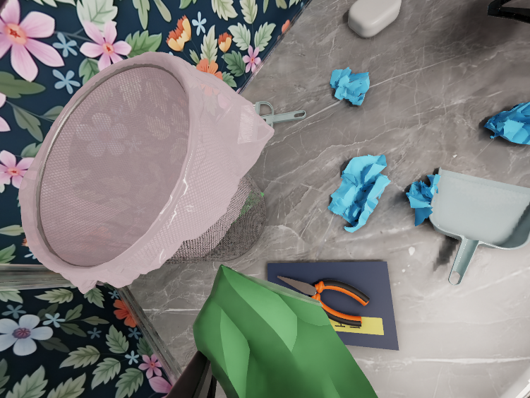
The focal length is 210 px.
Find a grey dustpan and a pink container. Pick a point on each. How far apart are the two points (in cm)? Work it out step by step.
Grey dustpan: at (507, 227), depth ≈ 32.1 cm
Pink container: at (98, 178), depth ≈ 34.7 cm
Gap across the image ≈ 63.9 cm
Depth gap = 34.7 - 32.1 = 2.6 cm
Distance = √(gap across the image² + depth gap²) = √(63.9² + 2.6²) = 64.0 cm
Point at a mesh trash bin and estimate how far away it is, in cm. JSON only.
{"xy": [224, 252], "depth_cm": 36.7}
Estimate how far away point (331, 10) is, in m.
0.51
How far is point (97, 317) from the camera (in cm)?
53.1
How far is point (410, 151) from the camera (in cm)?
39.0
